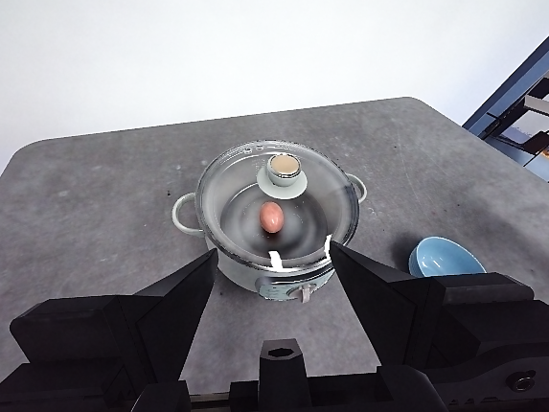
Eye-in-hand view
Give the 3D distance separating the clear glass lid at 263,183 and the grey-green pot at 306,278.
[1] 514 mm
[2] 259 mm
[3] 131 mm
[4] 1020 mm
3

What is the Euclidean distance between point 288,407 and point 453,9?
[1] 584 mm
[2] 1078 mm
2

farther from camera: the grey-green pot at 306,278 or point 20,133?
[1] the grey-green pot at 306,278
[2] point 20,133
2

How far are point 108,97 and point 534,25 from each other?
[1] 1638 mm
[2] 5204 mm
[3] 919 mm
[4] 2920 mm
1

